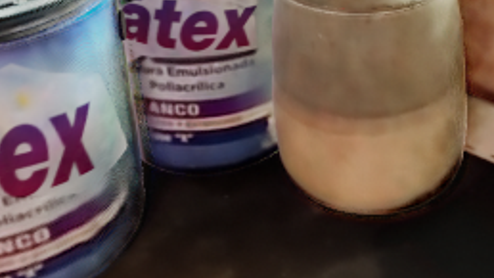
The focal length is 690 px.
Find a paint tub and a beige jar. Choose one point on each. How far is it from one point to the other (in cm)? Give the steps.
Paint tub: pixel (46, 129), depth: about 37.8 cm
Beige jar: pixel (372, 152), depth: about 44.2 cm
Gap in the image plane: about 18.2 cm
Depth gap = 44.2 - 37.8 = 6.4 cm
Distance = sqrt(gap in the image plane^2 + depth gap^2) = sqrt(18.2^2 + 6.4^2) = 19.3 cm
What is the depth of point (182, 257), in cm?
45.8
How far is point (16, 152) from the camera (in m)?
0.37
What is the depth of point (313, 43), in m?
0.41
